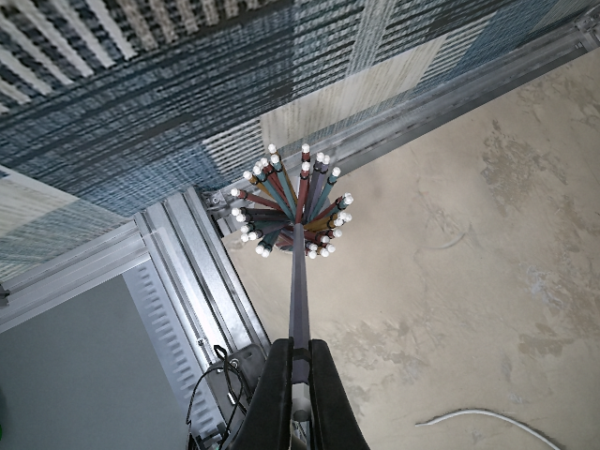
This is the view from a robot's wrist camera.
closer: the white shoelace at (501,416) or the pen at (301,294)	The pen
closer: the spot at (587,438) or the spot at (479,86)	The spot at (587,438)
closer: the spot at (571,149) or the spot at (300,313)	The spot at (300,313)
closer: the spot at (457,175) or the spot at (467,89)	The spot at (457,175)
